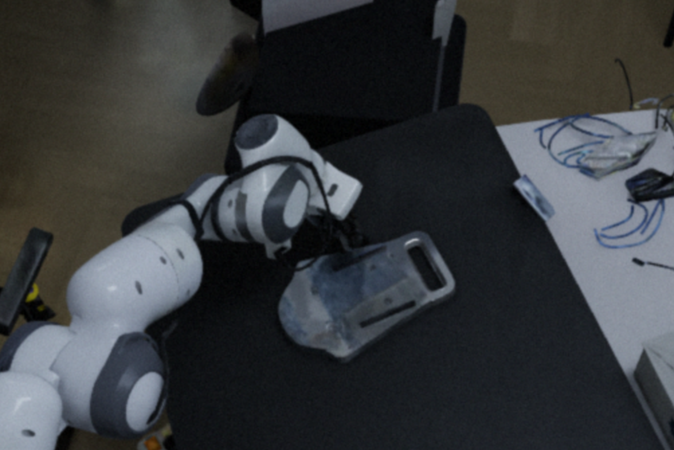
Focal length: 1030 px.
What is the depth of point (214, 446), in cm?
158.1
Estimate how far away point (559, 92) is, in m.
2.761
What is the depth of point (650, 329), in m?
1.623
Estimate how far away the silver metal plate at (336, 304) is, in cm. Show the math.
Physical span ≈ 28.5 cm
Edge pixels: (287, 336), (436, 247)
Span in pixels = √((436 − 287)² + (336 − 247)²) = 174 px
Depth = focal length × physical span ÷ span in pixels = 1030 × 28.5 ÷ 174 = 168.7 cm
